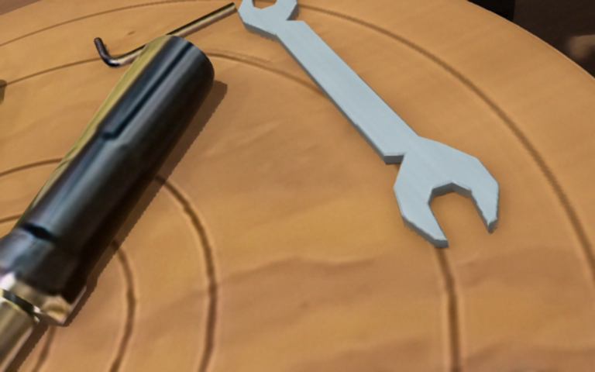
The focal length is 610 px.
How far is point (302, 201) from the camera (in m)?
0.16
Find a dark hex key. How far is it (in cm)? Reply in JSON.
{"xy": [177, 32], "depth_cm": 22.3}
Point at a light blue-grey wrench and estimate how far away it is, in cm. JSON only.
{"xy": [321, 65], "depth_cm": 18.7}
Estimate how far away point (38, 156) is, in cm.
20.0
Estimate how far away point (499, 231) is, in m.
0.14
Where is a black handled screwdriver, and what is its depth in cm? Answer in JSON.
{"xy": [137, 102], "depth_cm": 17.0}
